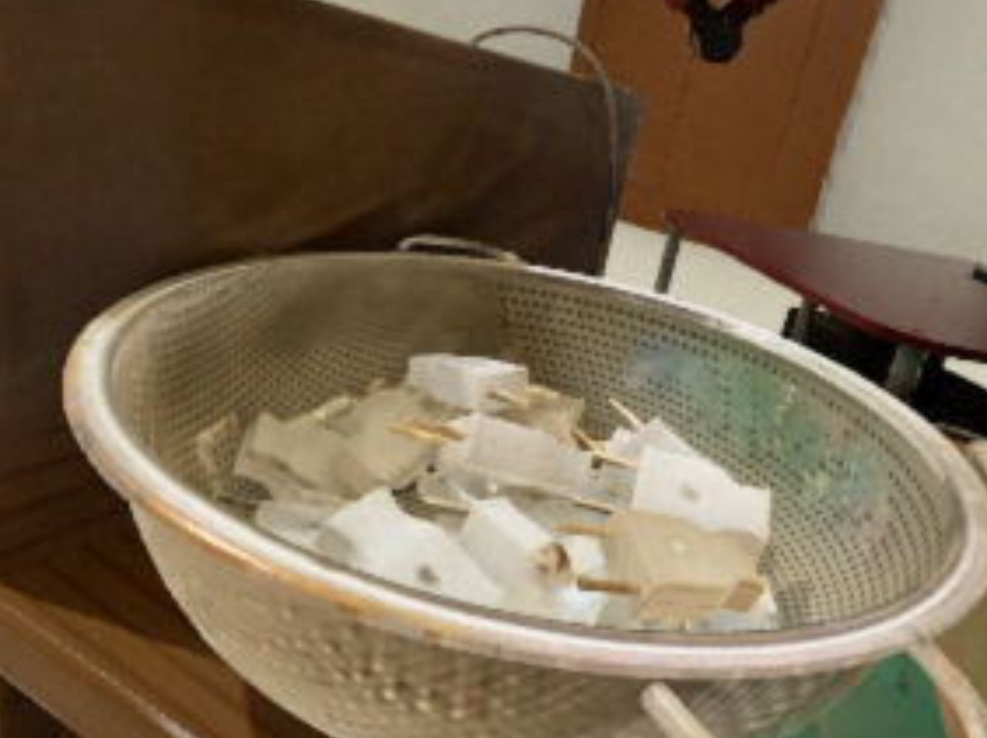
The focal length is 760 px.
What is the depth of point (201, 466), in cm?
23.6
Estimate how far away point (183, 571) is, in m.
0.148
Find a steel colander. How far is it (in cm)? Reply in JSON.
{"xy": [876, 568], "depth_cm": 22.9}
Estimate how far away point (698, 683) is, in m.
0.133
